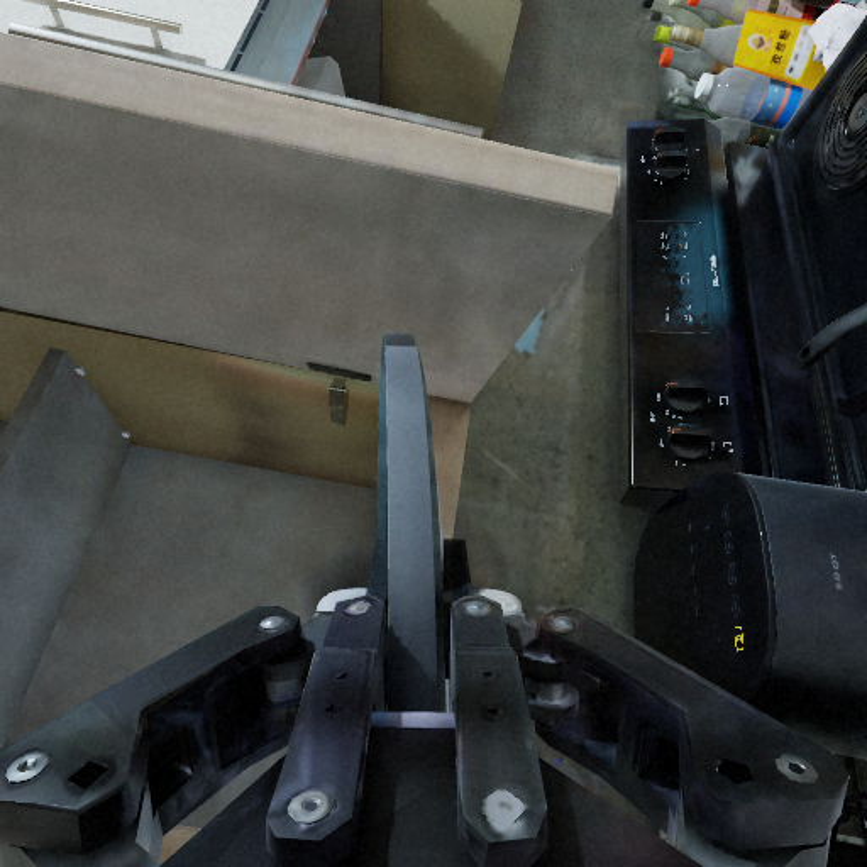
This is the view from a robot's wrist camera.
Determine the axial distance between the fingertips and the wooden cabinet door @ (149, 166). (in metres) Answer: 0.101
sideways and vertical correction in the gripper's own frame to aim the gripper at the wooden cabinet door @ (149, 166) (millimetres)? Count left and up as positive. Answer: (112, 129)
